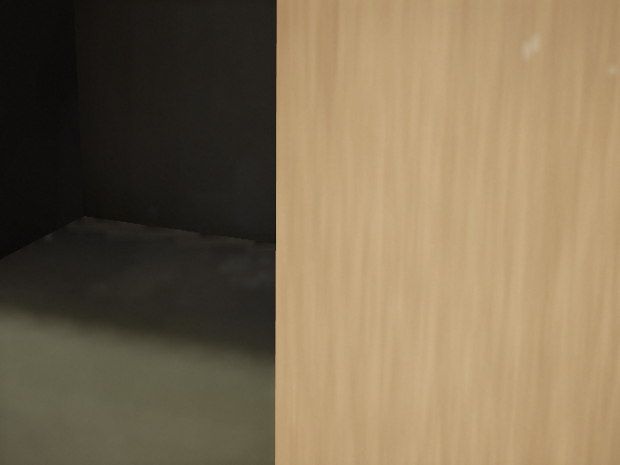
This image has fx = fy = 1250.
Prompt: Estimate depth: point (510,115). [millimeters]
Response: 352 mm.

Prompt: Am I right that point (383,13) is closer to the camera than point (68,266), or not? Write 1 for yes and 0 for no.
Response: 1

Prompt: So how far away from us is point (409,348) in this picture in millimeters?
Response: 386 mm.

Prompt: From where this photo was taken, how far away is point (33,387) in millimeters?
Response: 794 mm.

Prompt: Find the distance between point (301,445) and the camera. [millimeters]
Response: 411 mm.

